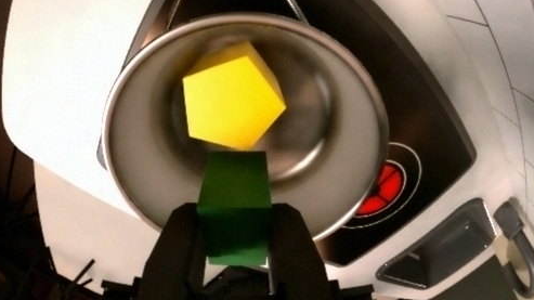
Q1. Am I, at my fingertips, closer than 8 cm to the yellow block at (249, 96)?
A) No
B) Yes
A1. B) Yes

